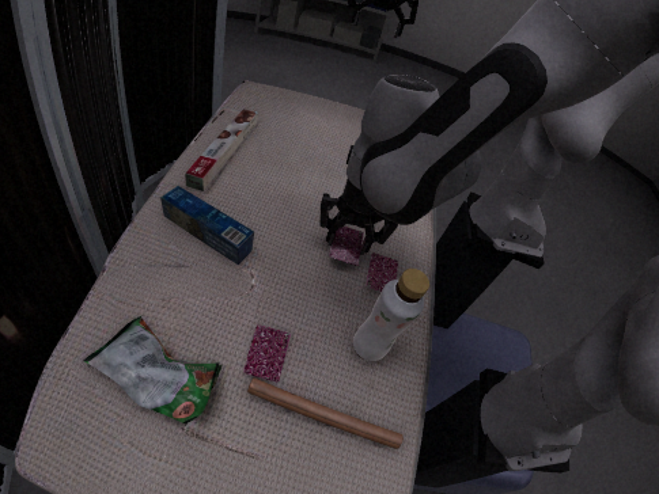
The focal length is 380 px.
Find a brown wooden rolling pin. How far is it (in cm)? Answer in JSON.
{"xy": [266, 392], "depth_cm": 52.9}
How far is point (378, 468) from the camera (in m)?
0.519
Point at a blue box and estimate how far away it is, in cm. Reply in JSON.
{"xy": [181, 204], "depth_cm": 65.4}
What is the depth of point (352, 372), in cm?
59.7
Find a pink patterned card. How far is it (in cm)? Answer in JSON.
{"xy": [340, 251], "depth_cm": 69.6}
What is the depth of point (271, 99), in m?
1.006
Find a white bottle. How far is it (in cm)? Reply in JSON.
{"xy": [390, 311], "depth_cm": 48.3}
